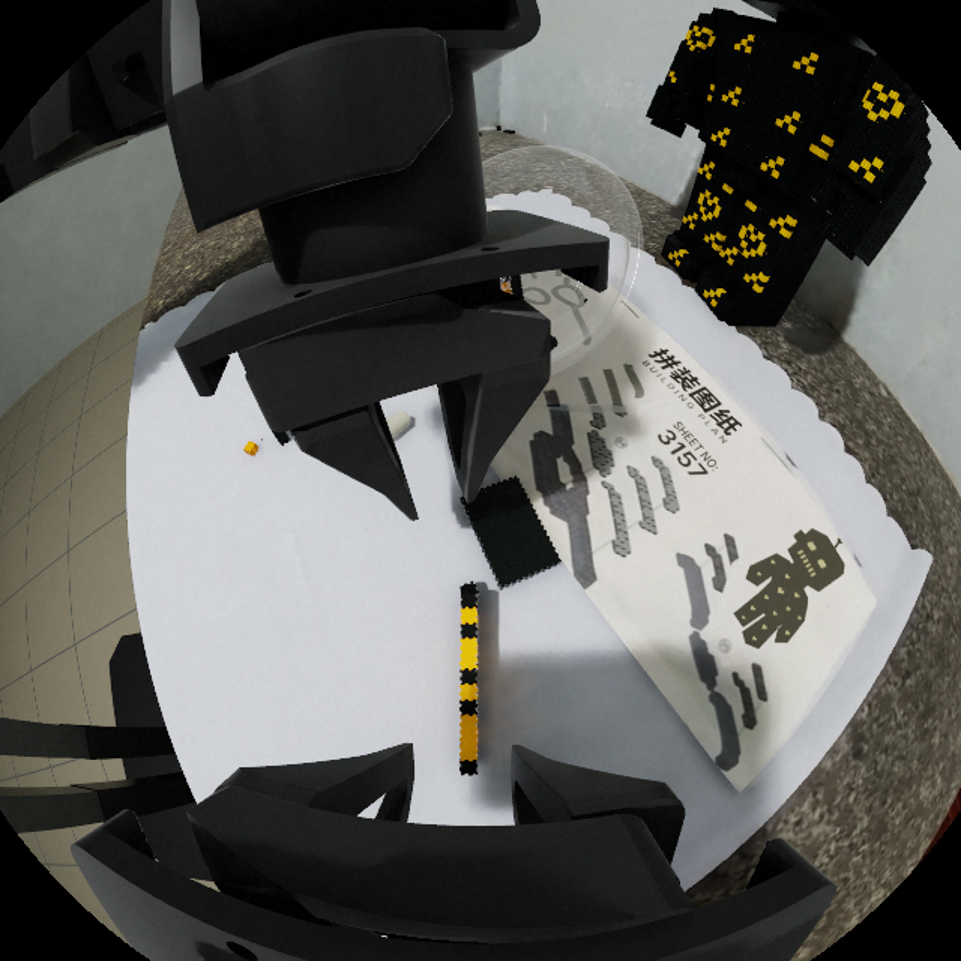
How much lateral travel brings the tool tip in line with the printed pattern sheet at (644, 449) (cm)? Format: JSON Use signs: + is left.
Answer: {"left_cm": -10.3}
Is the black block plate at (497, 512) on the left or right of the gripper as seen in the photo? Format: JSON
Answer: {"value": "right"}
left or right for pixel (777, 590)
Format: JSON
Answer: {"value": "right"}
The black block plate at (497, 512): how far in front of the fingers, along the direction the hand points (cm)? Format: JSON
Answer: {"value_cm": 7.6}
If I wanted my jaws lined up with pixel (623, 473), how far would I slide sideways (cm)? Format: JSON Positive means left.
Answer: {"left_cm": -8.6}
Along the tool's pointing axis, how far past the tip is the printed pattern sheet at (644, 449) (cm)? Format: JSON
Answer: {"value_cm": 9.4}
